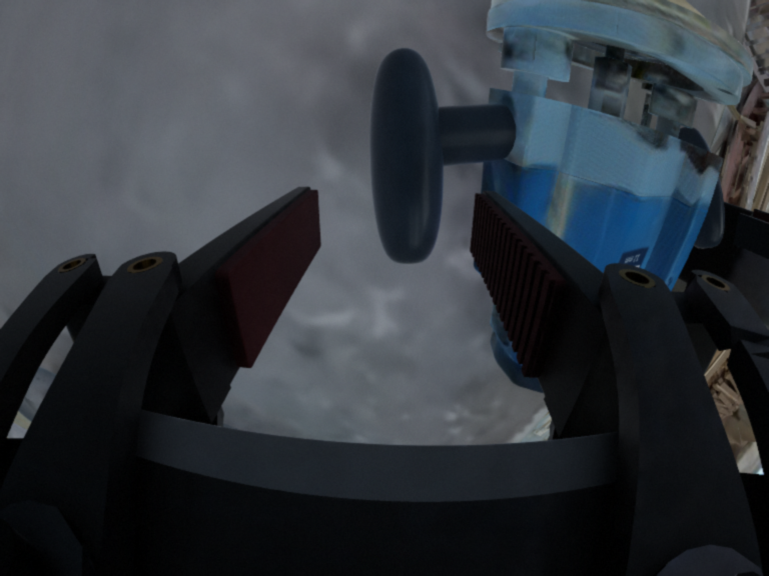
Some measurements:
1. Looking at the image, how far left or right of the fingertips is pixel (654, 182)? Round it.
0.13 metres to the right.
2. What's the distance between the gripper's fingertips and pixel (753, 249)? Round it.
0.25 metres.
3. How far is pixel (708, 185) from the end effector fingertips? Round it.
0.19 metres.
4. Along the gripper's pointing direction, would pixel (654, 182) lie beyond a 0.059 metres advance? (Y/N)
N.
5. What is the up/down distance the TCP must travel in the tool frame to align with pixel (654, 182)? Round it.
0.02 metres up.
